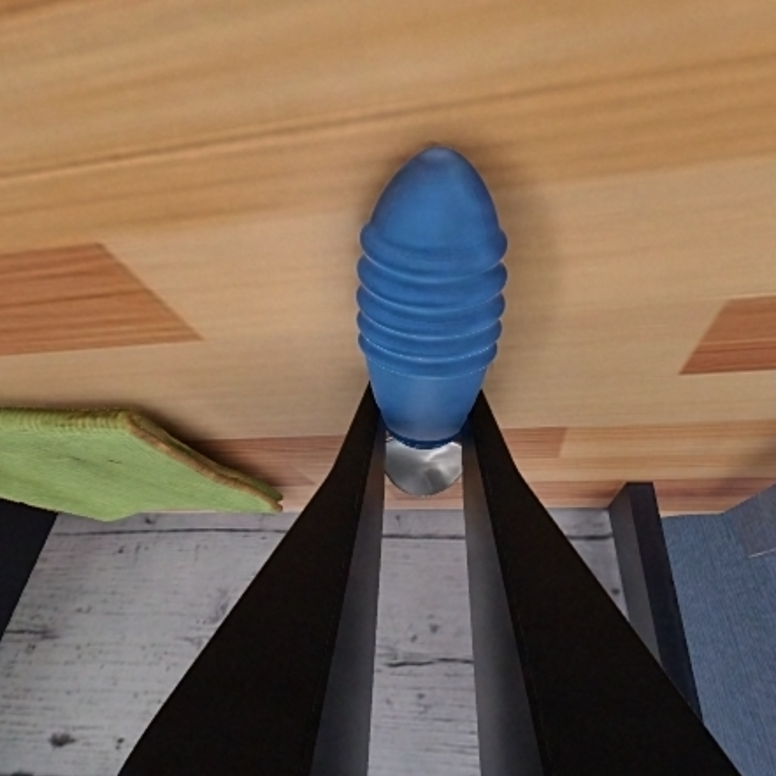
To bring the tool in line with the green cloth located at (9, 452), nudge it left.
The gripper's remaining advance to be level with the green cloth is 2 cm.
